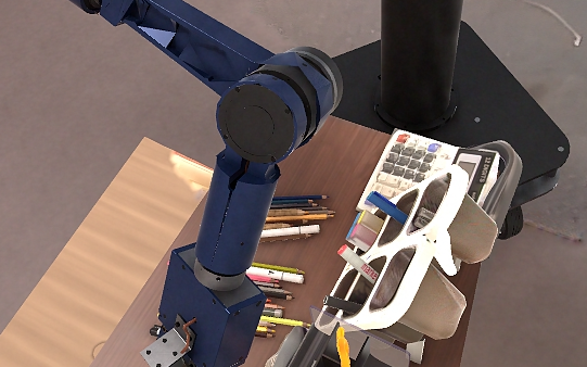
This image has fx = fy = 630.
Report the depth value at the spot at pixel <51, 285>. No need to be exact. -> Around 123 centimetres.
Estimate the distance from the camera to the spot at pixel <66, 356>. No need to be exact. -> Around 115 centimetres.
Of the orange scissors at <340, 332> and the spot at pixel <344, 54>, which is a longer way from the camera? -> The spot at pixel <344, 54>.
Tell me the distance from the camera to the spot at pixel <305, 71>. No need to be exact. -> Around 46 centimetres.
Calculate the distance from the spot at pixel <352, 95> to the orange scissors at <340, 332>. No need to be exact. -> Around 92 centimetres.
